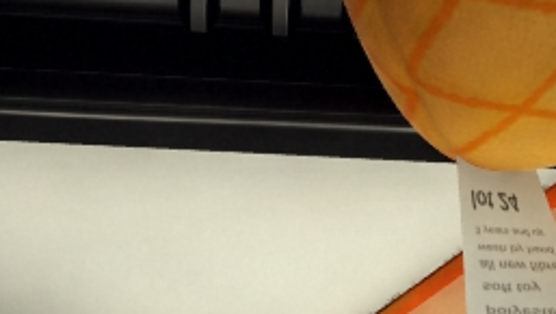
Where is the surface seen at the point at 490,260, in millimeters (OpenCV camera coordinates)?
(36, 18, 239)

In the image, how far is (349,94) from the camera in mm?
289

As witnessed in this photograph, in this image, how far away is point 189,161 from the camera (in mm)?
326

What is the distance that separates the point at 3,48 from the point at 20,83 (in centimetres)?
1.3

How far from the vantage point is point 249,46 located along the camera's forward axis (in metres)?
0.303

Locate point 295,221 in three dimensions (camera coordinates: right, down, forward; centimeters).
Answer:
(0.4, 1.5, 33.0)

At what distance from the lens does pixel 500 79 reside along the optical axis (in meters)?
0.225

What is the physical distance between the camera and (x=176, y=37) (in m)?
0.306

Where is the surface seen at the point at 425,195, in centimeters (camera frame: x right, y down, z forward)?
(3.4, 0.9, 32.5)

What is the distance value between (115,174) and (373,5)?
0.378ft

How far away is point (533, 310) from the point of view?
9.28 inches

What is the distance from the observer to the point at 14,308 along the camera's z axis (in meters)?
0.347

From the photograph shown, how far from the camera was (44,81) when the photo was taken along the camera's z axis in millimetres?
292

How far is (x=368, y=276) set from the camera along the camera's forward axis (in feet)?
1.100
